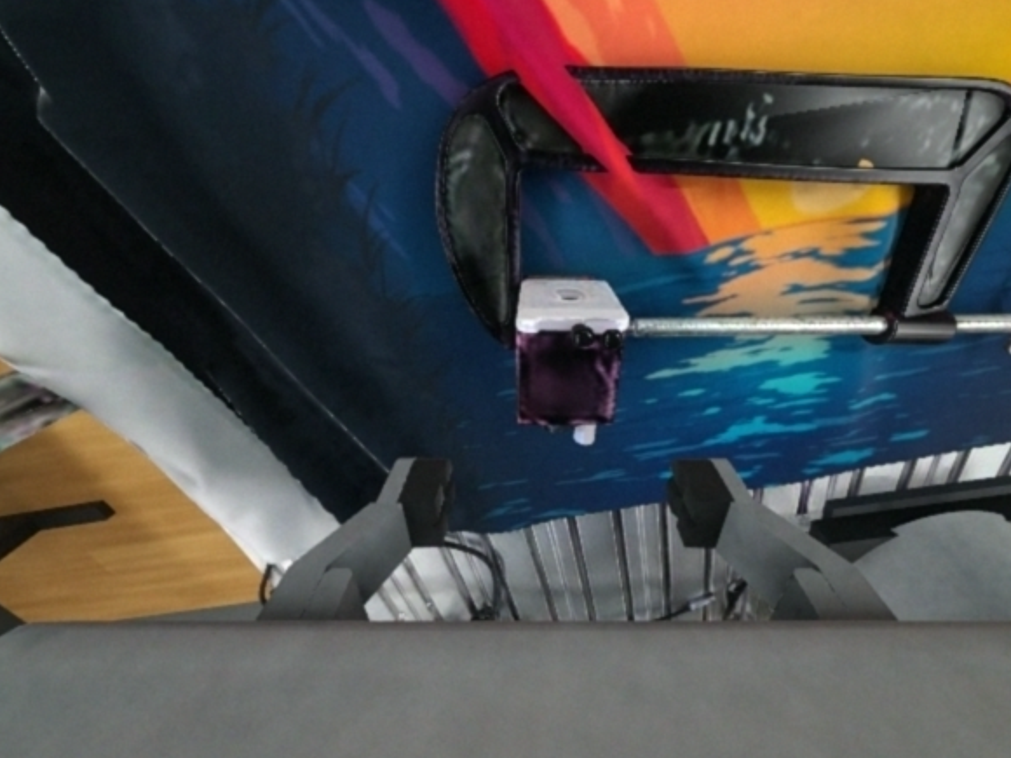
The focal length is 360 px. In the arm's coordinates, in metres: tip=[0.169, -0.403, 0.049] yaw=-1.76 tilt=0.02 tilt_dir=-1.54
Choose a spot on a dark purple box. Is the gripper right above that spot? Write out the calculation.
Dark purple box: at (586, 323)
Going straight down, the gripper lands at: (552, 384)
Error right in the picture ≈ 0.013 m
Error up in the picture ≈ 0.030 m
Picture right, in the arm's axes = (cos(yaw), sin(yaw)) = (cos(-1.76), sin(-1.76)) = (-0.188, -0.982)
Picture up, in the arm's axes = (-sin(yaw), cos(yaw)) = (0.982, -0.188)
Move = error right * picture right + error up * picture up = 0.013 * (-0.188, -0.982) + 0.030 * (0.982, -0.188) = (0.027, -0.018) m
New position = tip + move = (0.169, -0.403) + (0.027, -0.018) = (0.196, -0.421) m
Length of the move = sqrt(0.027^2 + (-0.018)^2) = 0.032 m
Lined up (within 0.02 m)? 0.032 >= 0.02, so no
